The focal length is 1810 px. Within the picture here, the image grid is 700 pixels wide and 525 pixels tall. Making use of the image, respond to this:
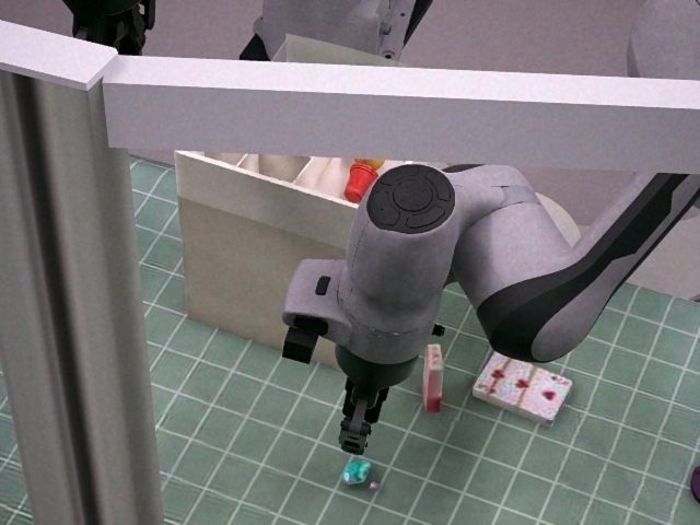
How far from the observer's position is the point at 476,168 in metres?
1.522

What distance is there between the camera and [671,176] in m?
1.420

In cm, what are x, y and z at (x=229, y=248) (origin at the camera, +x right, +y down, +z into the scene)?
(-12.0, -1.4, 180.1)

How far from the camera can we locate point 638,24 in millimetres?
1449

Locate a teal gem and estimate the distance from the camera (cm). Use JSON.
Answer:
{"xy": [353, 470], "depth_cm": 176.3}

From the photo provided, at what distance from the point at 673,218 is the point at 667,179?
4.8 centimetres

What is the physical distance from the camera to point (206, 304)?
1.884 m

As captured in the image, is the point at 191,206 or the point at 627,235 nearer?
the point at 627,235

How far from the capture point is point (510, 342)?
57.82 inches

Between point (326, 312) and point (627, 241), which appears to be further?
point (326, 312)

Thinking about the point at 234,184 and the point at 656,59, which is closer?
the point at 656,59

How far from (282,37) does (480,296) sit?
73.7 centimetres

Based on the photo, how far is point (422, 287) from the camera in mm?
1480

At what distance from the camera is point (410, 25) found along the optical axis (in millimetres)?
2216

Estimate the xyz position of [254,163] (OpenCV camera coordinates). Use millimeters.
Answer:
(-93, -97, 1763)

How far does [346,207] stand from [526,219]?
0.804ft

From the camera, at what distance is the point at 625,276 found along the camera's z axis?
4.840 ft

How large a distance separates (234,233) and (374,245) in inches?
13.94
